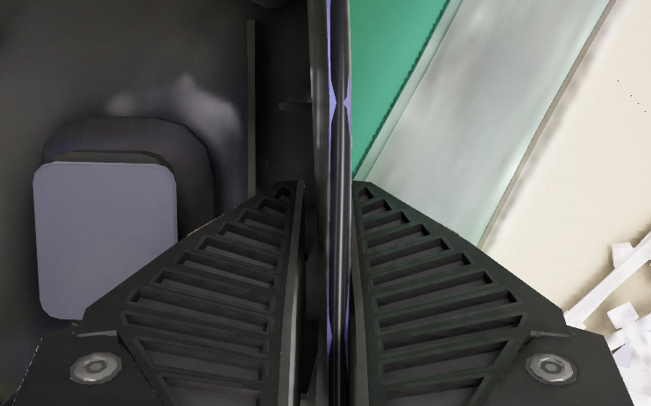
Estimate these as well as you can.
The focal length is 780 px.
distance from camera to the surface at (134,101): 16.6cm
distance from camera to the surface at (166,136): 16.1cm
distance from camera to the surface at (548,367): 8.7cm
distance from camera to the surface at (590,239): 22.9cm
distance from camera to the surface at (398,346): 9.2cm
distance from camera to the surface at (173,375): 8.6cm
